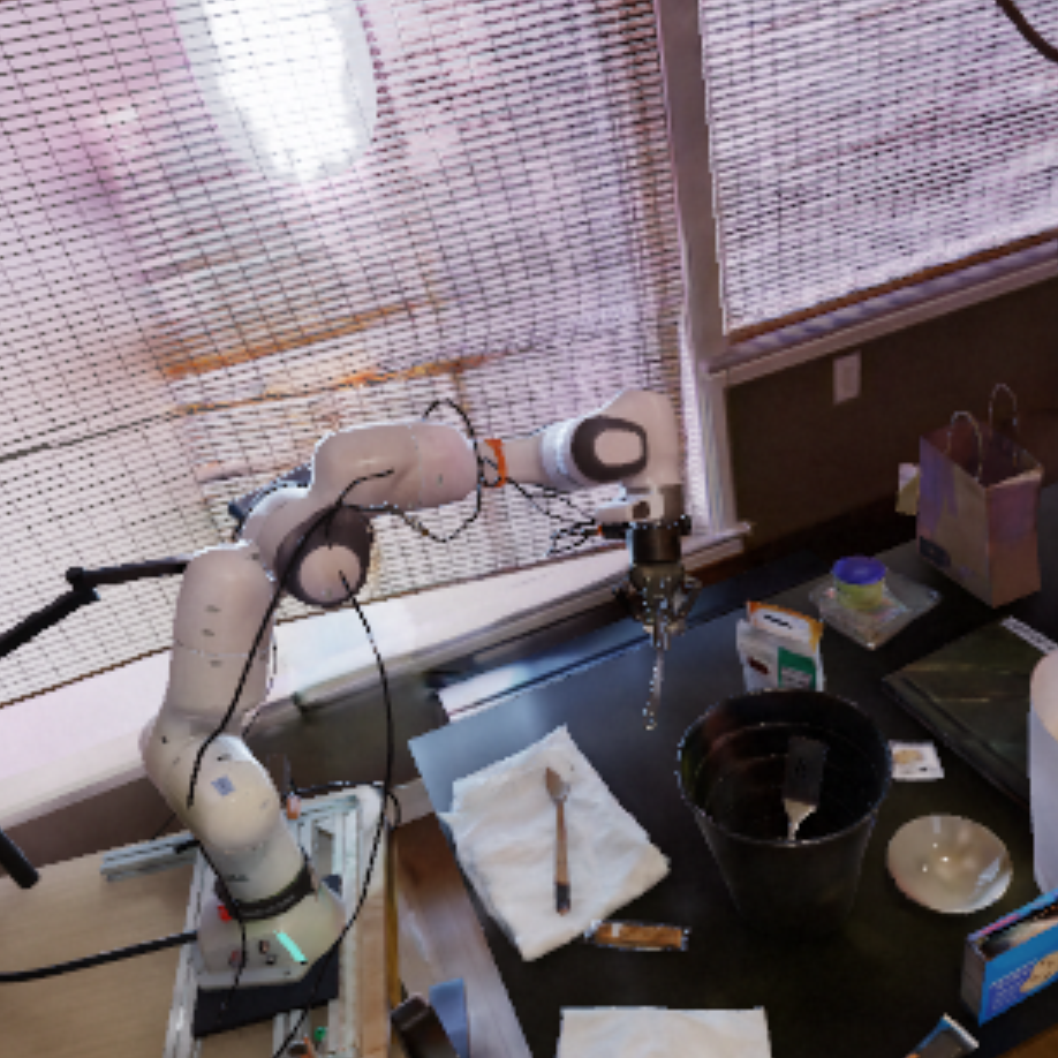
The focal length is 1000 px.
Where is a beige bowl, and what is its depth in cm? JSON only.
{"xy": [980, 862], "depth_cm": 142.2}
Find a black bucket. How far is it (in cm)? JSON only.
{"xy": [734, 810], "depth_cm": 145.5}
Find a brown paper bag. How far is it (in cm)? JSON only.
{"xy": [987, 482], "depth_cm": 190.2}
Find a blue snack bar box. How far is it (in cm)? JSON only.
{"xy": [1007, 945], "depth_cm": 118.0}
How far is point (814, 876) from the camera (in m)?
1.254
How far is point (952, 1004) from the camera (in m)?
1.293
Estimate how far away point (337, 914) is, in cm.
145.9
